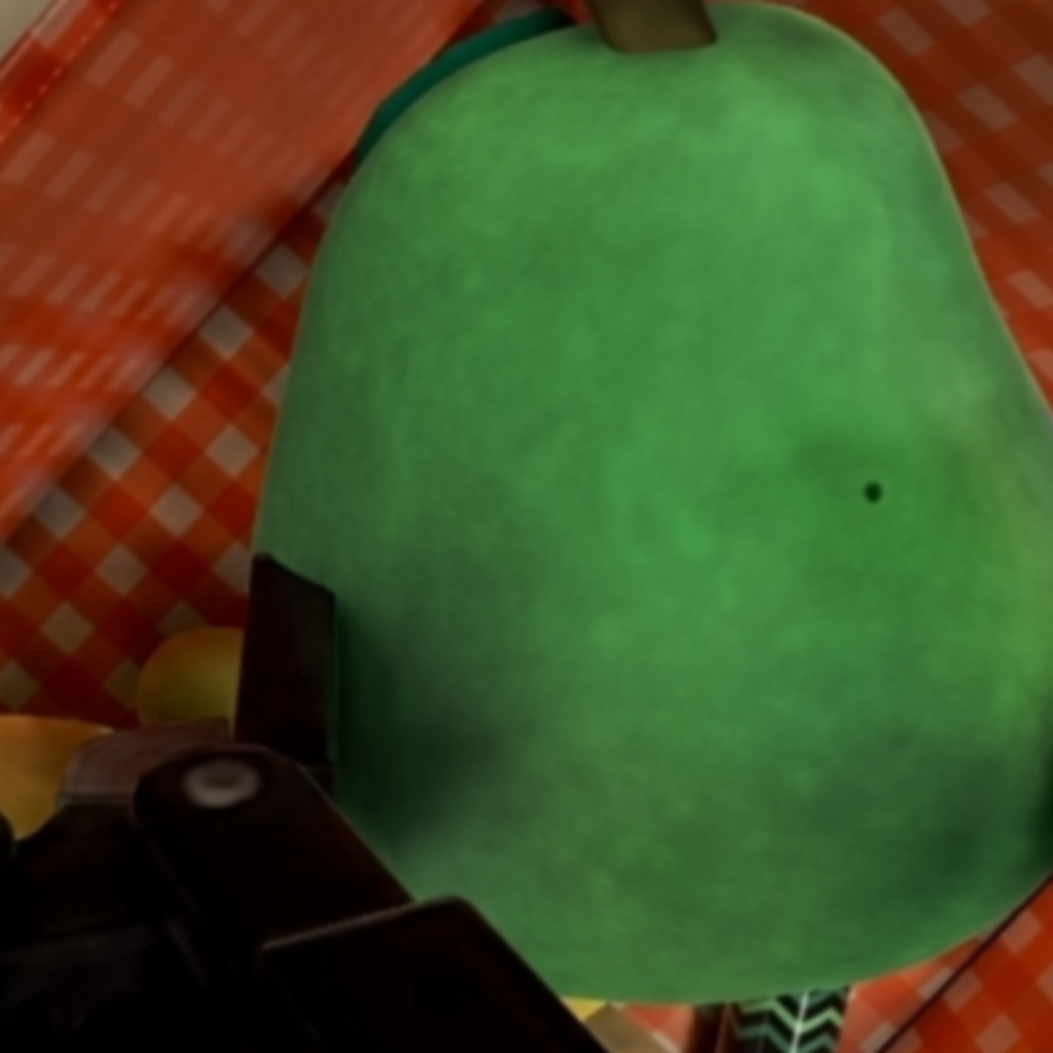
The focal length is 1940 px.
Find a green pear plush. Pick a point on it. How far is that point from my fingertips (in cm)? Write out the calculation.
Where the fingertips would meet: at (661, 635), depth ≈ 17.1 cm
Green pear plush: at (704, 739), depth ≈ 14.4 cm
Forward = object depth - fingertip depth = 14.4 - 17.1 = -2.7 cm
Right of the fingertips ≈ -0.2 cm
Down from the fingertips ≈ 0.5 cm
Straight-line distance = sqrt(forward^2 + right^2 + down^2) = sqrt((-2.7)^2 + (-0.2)^2 + 0.5^2) = 2.8 cm
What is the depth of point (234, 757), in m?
0.12
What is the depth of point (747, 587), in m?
0.14
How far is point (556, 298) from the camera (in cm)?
14.4
